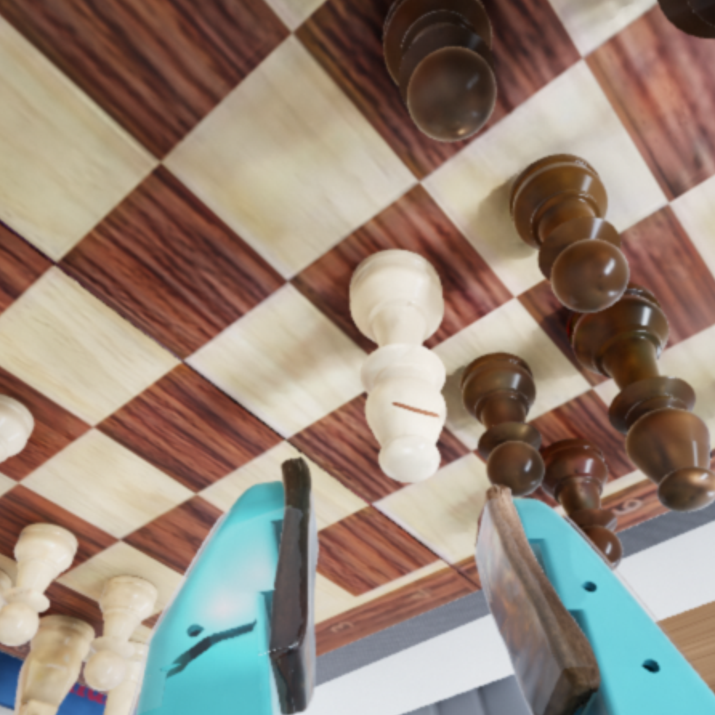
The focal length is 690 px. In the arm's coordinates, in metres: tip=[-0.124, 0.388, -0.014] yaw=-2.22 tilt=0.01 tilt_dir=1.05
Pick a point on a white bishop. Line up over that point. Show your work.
White bishop: pixel (406, 300)
Spot straight below the gripper: (363, 381)
Error right in the picture ≈ 0.007 m
Error up in the picture ≈ 0.006 m
Picture right, in the arm's axes = (cos(yaw), sin(yaw)) = (cos(-2.22), sin(-2.22)) = (-0.605, -0.797)
Picture up, in the arm's axes = (-sin(yaw), cos(yaw)) = (0.797, -0.605)
Move = error right × picture right + error up × picture up = 0.007 × (-0.605, -0.797) + 0.006 × (0.797, -0.605) = (0.001, -0.009) m
Goal = tip + move = (-0.124, 0.388) + (0.001, -0.009) = (-0.123, 0.379) m
Distance to move = √(0.001² + (-0.009)²) = 0.009 m
Already lined up (within 0.02 m)? 0.009 < 0.02, so yes
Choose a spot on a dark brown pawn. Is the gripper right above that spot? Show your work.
Dark brown pawn: pixel (581, 255)
Spot straight below the gripper: (363, 381)
Error right in the picture ≈ 0.030 m
Error up in the picture ≈ 0.024 m
Picture right, in the arm's axes = (cos(yaw), sin(yaw)) = (cos(-2.22), sin(-2.22)) = (-0.605, -0.797)
Picture up, in the arm's axes = (-sin(yaw), cos(yaw)) = (0.797, -0.605)
Move = error right × picture right + error up × picture up = 0.030 × (-0.605, -0.797) + 0.024 × (0.797, -0.605) = (0.001, -0.038) m
Goal = tip + move = (-0.124, 0.388) + (0.001, -0.038) = (-0.123, 0.350) m
Distance to move = √(0.001² + (-0.038)²) = 0.038 m
Lined up (within 0.02 m)? 0.038 ≥ 0.02, so no
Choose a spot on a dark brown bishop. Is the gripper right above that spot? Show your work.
Dark brown bishop: pixel (670, 444)
Spot straight below the gripper: (363, 381)
Error right in the picture ≈ 0.045 m
Error up in the picture ≈ -0.002 m
Picture right, in the arm's axes = (cos(yaw), sin(yaw)) = (cos(-2.22), sin(-2.22)) = (-0.605, -0.797)
Picture up, in the arm's axes = (-sin(yaw), cos(yaw)) = (0.797, -0.605)
Move = error right × picture right + error up × picture up = 0.045 × (-0.605, -0.797) + (-0.002) × (0.797, -0.605) = (-0.029, -0.035) m
Goal = tip + move = (-0.124, 0.388) + (-0.029, -0.035) = (-0.153, 0.353) m
Distance to move = √((-0.029)² + (-0.035)²) = 0.045 m
Lined up (within 0.02 m)? 0.045 ≥ 0.02, so no
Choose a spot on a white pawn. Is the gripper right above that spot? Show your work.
White pawn: pixel (52, 552)
Spot straight below the gripper: (363, 381)
Error right in the picture ≈ -0.078 m
Error up in the picture ≈ -0.074 m
Picture right, in the arm's axes = (cos(yaw), sin(yaw)) = (cos(-2.22), sin(-2.22)) = (-0.605, -0.797)
Picture up, in the arm's axes = (-sin(yaw), cos(yaw)) = (0.797, -0.605)
Move = error right × picture right + error up × picture up = -0.078 × (-0.605, -0.797) + (-0.074) × (0.797, -0.605) = (-0.012, 0.107) m
Goal = tip + move = (-0.124, 0.388) + (-0.012, 0.107) = (-0.136, 0.495) m
Distance to move = √((-0.012)² + 0.107²) = 0.108 m
Lined up (within 0.02 m)? 0.108 ≥ 0.02, so no
